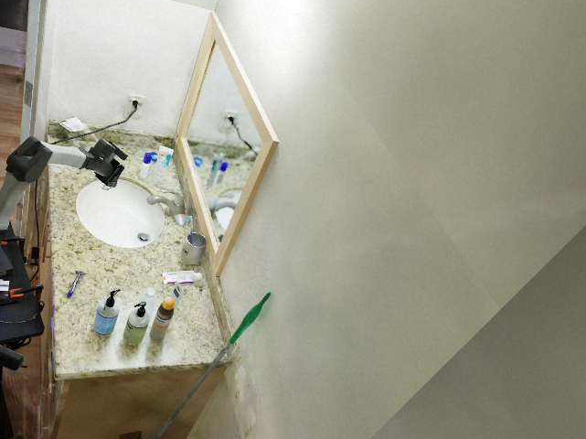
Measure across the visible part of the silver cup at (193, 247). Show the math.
Real size ≈ 12.2 cm
Edge pixels: (188, 263), (198, 233)
Size in the image = sqrt((198 - 188)^2 + (263 - 233)^2) = 32 px
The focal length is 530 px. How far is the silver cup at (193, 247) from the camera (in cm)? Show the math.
Distance = focal length * real size / size in the image = 530 * 12.2 / 32 = 202.1 cm
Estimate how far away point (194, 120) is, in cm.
231.5
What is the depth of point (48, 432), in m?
1.93
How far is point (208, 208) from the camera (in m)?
2.10
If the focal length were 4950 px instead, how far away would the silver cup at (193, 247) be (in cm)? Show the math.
Distance = focal length * real size / size in the image = 4950 * 12.2 / 32 = 1887.2 cm
